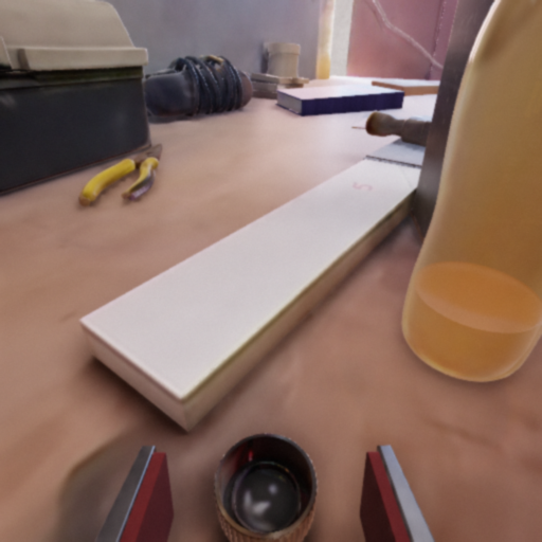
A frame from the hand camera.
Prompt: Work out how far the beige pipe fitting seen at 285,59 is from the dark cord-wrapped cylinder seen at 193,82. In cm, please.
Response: 36.3cm

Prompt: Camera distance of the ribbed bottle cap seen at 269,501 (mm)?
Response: 110mm

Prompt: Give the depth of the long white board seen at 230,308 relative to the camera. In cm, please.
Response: 15.8cm

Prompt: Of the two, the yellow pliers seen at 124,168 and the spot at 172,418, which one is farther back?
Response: the yellow pliers seen at 124,168

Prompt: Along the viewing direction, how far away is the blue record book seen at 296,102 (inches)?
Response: 25.8in

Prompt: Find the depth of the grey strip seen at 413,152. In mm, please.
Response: 356mm

